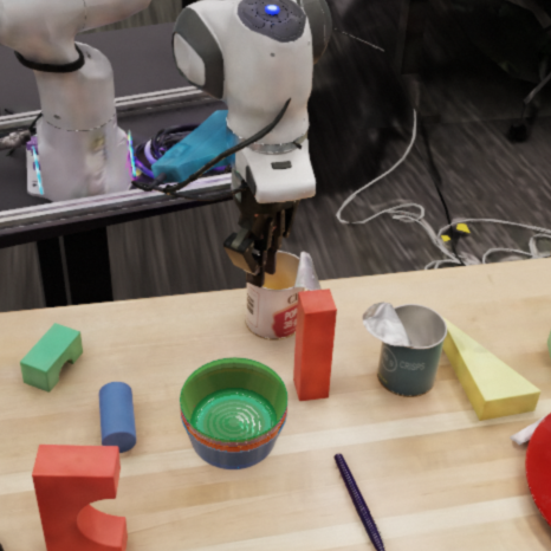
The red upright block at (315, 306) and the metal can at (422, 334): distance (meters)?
0.19
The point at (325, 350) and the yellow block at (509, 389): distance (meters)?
0.23
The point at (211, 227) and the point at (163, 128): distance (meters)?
1.28
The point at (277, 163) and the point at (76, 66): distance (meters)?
0.50
